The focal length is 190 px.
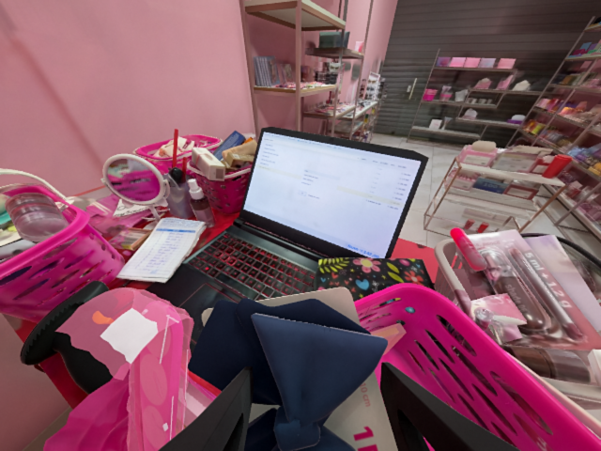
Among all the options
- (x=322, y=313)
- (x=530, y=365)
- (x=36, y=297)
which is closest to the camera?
(x=322, y=313)

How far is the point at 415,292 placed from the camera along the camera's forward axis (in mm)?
214

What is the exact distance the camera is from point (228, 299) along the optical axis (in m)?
0.331

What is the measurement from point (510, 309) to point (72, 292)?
23.44 inches

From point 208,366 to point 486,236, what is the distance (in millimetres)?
378

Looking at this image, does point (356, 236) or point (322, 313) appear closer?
point (322, 313)

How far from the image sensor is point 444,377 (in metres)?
0.216

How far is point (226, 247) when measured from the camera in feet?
1.384

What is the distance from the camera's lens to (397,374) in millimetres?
72

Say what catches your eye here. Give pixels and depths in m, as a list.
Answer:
- pink basket (74,229): 0.284 m
- white notepad (163,256): 0.395 m
- goods (566,274): 0.224 m
- pink plastic packaging (107,326): 0.119 m

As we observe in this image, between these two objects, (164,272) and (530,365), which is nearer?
(530,365)

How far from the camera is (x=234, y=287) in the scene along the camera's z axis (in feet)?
1.143

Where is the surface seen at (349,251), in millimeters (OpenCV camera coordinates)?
(99, 52, 391)

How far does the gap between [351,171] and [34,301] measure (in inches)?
21.15

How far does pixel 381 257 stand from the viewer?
36.8 cm

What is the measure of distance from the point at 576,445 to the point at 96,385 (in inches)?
17.24

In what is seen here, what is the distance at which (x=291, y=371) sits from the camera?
0.253 ft

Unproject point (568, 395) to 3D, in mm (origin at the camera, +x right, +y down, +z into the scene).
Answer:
(213, 135, 154)
